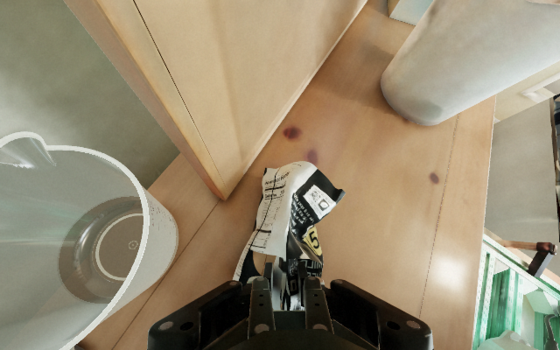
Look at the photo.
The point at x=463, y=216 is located 13.1 inches from the end effector's fingertips.
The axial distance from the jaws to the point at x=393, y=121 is 6.4 inches.
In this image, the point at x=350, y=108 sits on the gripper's right.
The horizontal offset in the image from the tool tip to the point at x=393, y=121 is 8.3 inches right.
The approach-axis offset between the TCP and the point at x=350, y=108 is 6.0 inches.
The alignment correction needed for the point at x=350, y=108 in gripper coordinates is 5.0 inches right and 9.3 inches up.
